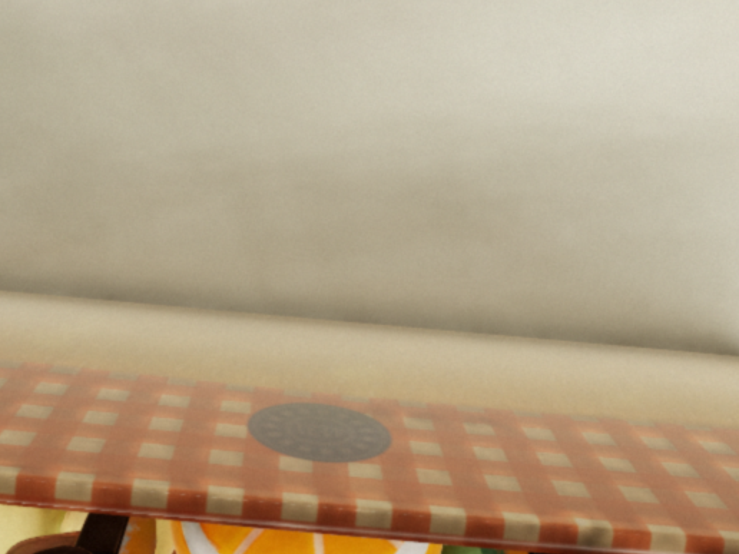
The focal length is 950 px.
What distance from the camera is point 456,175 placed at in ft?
0.717

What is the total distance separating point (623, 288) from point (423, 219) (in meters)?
0.052

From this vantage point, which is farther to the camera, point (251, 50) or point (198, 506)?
point (251, 50)

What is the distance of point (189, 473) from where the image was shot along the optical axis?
137 mm

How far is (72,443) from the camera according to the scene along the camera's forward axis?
14.1cm

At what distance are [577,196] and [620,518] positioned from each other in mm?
98

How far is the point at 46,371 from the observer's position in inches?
6.56

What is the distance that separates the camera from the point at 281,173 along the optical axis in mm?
216

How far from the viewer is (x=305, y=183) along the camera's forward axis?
8.55 inches

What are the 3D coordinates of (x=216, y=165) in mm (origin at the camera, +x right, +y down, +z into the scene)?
(-34, -25, 214)

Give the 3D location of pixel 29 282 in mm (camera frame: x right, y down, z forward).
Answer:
(-81, 1, 222)

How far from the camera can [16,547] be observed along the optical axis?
0.148 m

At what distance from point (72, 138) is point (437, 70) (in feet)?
0.269

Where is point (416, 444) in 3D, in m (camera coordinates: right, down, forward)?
(0.008, 0.028, 0.157)

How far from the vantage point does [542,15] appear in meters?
0.205

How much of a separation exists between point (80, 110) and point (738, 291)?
15.9cm

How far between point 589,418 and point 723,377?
56 millimetres

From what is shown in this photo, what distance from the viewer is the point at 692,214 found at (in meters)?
0.226

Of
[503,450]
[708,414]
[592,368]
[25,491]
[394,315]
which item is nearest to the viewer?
[25,491]

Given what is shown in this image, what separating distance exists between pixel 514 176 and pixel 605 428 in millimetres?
68

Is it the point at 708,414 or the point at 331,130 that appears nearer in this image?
the point at 708,414

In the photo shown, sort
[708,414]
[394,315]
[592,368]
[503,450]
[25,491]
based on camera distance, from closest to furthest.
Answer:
[25,491], [503,450], [708,414], [592,368], [394,315]
